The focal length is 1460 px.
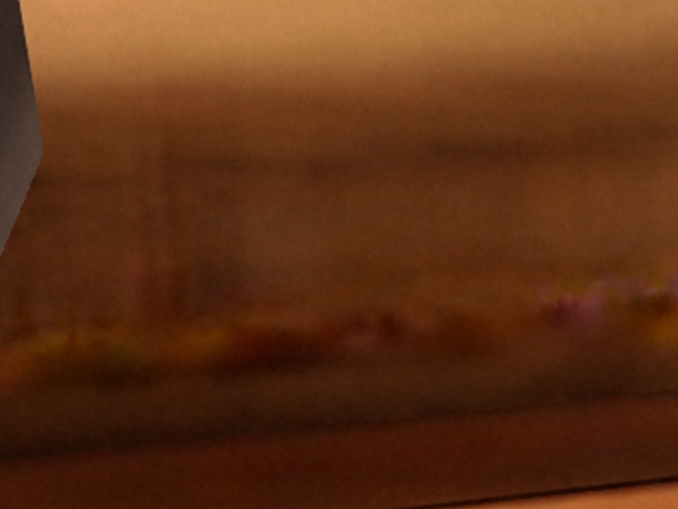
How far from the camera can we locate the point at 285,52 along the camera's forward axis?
0.17 m

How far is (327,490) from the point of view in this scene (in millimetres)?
126

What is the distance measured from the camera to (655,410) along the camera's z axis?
0.16 metres

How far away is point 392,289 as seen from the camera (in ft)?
0.56

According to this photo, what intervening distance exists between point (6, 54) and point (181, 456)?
8.7cm

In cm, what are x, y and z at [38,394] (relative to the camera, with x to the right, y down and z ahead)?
(-3.3, 1.6, 16.5)

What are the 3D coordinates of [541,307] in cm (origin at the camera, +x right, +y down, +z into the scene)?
(2.4, 0.6, 17.2)

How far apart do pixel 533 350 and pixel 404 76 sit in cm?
3.6

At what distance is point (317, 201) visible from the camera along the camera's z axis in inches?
6.64

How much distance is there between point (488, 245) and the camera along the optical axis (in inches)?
6.73

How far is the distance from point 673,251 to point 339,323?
0.04 m

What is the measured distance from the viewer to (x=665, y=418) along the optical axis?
150 millimetres

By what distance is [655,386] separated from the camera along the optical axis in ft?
0.57

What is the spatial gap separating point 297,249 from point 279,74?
2.0 centimetres

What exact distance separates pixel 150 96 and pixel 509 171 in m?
0.04

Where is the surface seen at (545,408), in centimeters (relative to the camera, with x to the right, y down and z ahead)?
(2.4, 1.8, 16.6)

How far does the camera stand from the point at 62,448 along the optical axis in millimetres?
165
